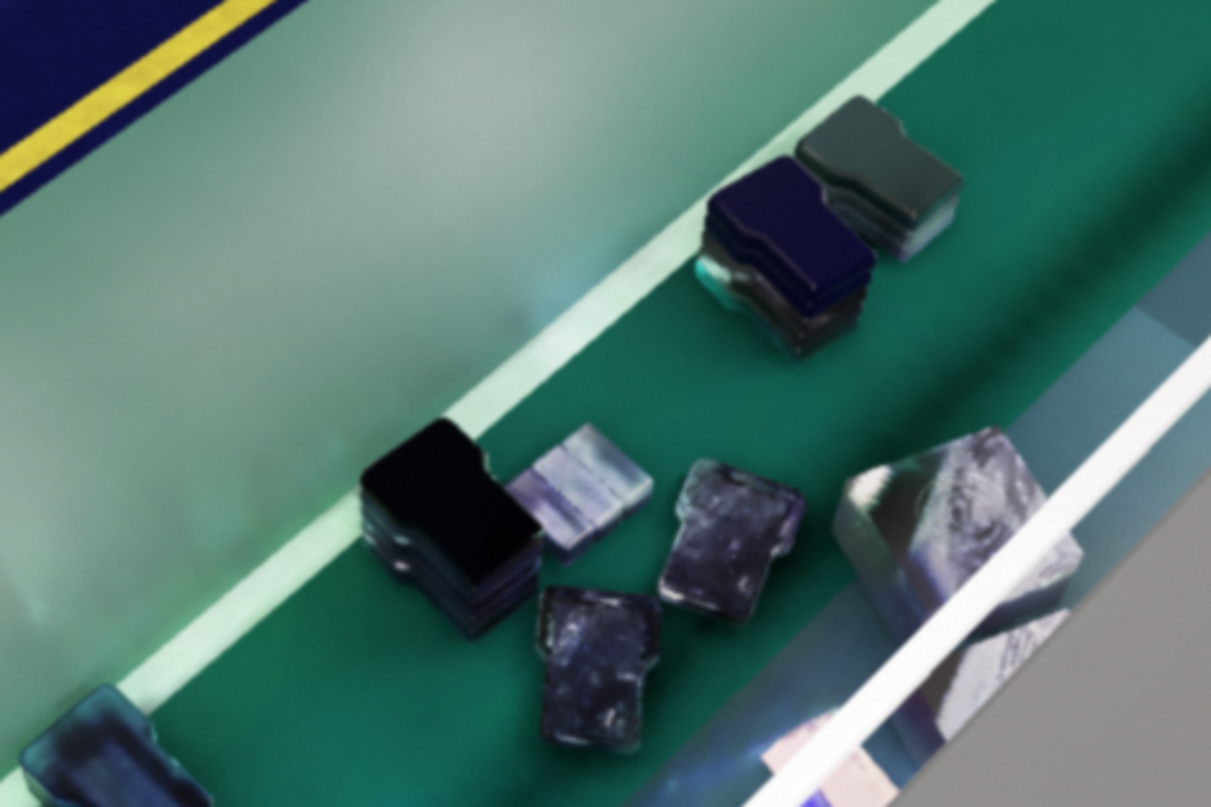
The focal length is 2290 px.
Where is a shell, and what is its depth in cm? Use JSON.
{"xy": [849, 137], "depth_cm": 221.6}
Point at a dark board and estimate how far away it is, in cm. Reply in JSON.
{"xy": [731, 499], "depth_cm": 203.9}
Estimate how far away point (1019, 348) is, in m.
2.161
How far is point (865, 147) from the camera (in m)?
2.209
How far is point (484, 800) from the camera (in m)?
1.895
